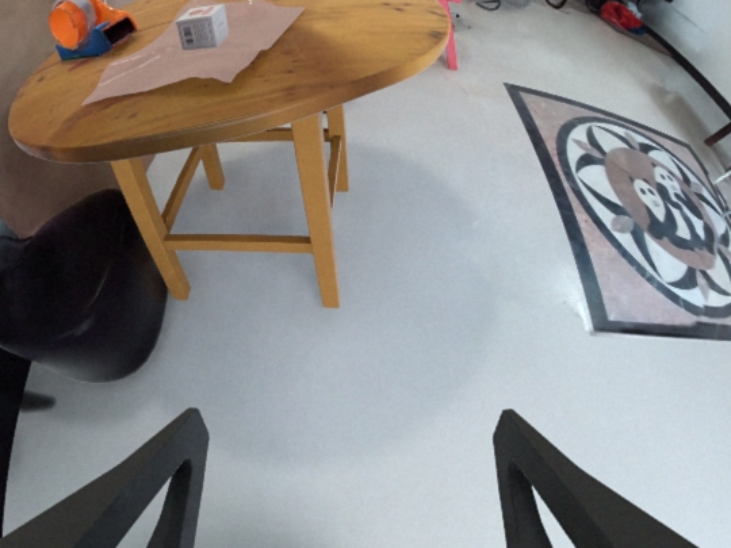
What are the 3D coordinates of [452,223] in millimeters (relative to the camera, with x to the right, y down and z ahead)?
(225, -132, 968)

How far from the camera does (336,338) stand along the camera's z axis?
2.553 feet

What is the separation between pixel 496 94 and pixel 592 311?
98.0 cm

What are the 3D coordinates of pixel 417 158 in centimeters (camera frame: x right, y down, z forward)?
(15.4, -34.5, 110.0)

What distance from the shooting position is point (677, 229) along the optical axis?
107.5cm

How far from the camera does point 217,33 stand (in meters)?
0.351

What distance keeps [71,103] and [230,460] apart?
0.640m

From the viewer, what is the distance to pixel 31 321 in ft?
1.573

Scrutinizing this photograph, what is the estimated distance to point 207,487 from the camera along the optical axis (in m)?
0.594

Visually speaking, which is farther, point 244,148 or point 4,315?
point 244,148

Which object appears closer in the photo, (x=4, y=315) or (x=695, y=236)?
(x=4, y=315)

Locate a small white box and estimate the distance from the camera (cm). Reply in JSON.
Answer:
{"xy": [203, 23], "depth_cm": 33.2}

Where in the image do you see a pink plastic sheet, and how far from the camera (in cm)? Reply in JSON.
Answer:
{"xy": [237, 53], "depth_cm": 32.9}

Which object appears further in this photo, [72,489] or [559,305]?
[559,305]

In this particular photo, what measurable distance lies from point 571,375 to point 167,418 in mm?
883

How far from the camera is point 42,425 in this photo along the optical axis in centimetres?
60.8

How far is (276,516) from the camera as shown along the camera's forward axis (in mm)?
578

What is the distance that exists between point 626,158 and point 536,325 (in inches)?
38.96

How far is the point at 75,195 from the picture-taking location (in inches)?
28.83
